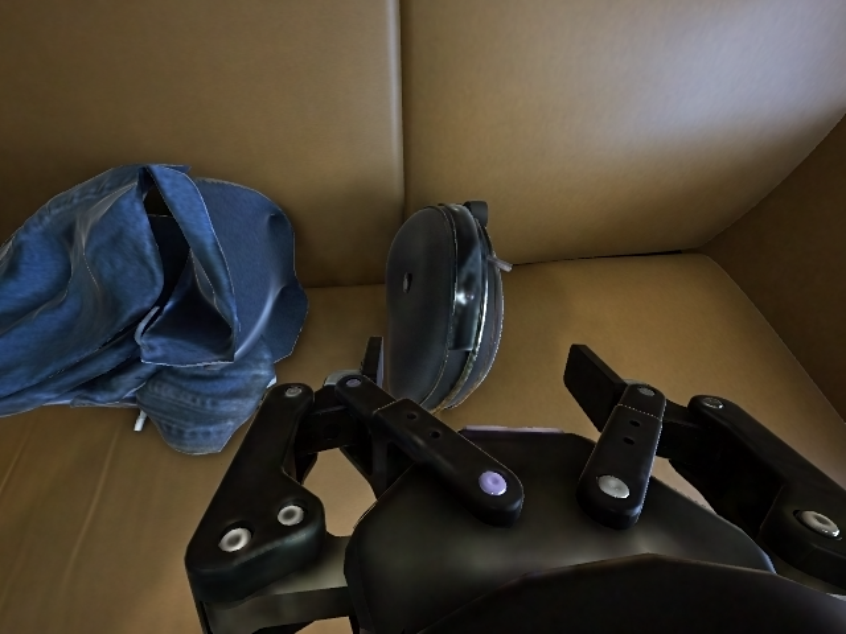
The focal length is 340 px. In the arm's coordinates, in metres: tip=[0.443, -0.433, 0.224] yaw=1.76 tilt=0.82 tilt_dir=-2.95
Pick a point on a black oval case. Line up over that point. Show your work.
Black oval case: pixel (431, 324)
Spot straight below the gripper: (432, 429)
Gap right in the picture: about -0.013 m
Gap up in the picture: about 0.072 m
Picture right, in the arm's axes = (cos(yaw), sin(yaw)) = (cos(1.76), sin(1.76)) = (-0.188, 0.982)
Picture up, in the arm's axes = (-sin(yaw), cos(yaw)) = (-0.982, -0.188)
Move = gap right * picture right + gap up * picture up = -0.013 * (-0.188, 0.982) + 0.072 * (-0.982, -0.188) = (-0.068, -0.026) m
New position = tip + move = (0.443, -0.433) + (-0.068, -0.026) = (0.375, -0.459) m
Distance to move = sqrt((-0.068)^2 + (-0.026)^2) = 0.073 m
Already lined up (within 0.02 m)? 0.073 >= 0.02, so no
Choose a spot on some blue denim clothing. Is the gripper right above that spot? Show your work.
Blue denim clothing: pixel (169, 330)
Spot straight below the gripper: (432, 429)
Gap right in the picture: about -0.245 m
Gap up in the picture: about 0.054 m
Picture right, in the arm's axes = (cos(yaw), sin(yaw)) = (cos(1.76), sin(1.76)) = (-0.188, 0.982)
Picture up, in the arm's axes = (-sin(yaw), cos(yaw)) = (-0.982, -0.188)
Move = gap right * picture right + gap up * picture up = -0.245 * (-0.188, 0.982) + 0.054 * (-0.982, -0.188) = (-0.007, -0.251) m
New position = tip + move = (0.443, -0.433) + (-0.007, -0.251) = (0.436, -0.684) m
Distance to move = sqrt((-0.007)^2 + (-0.251)^2) = 0.251 m
Lined up (within 0.02 m)? 0.251 >= 0.02, so no
